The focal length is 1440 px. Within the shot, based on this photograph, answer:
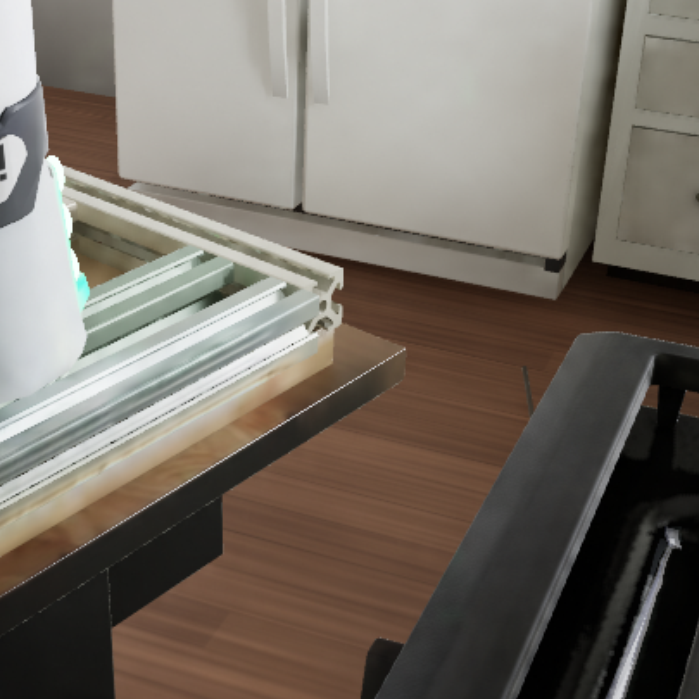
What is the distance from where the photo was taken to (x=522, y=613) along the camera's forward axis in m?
0.402

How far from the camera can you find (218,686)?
69.14 inches

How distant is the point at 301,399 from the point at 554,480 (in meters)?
0.436

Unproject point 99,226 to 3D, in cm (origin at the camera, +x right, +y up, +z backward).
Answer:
(-16.8, 8.2, -96.4)

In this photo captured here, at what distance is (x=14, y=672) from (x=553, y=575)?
1.359 feet

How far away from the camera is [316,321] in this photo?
2.914 feet

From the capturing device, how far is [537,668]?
43.8 centimetres

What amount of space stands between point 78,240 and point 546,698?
632mm

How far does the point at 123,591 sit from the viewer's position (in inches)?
38.71

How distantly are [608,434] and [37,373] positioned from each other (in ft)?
1.067

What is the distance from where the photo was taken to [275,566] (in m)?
1.974

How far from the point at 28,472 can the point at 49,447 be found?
0.070 feet

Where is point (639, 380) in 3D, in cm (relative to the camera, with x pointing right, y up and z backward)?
(10.5, -1.1, -52.6)

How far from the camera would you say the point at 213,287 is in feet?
2.903

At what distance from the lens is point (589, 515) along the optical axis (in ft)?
1.495

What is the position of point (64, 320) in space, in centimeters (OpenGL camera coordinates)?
(-14.4, 1.5, -72.7)

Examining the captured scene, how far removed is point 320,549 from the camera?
2014 millimetres

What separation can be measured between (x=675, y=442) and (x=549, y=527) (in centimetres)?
13.6

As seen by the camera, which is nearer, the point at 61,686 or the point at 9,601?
the point at 9,601
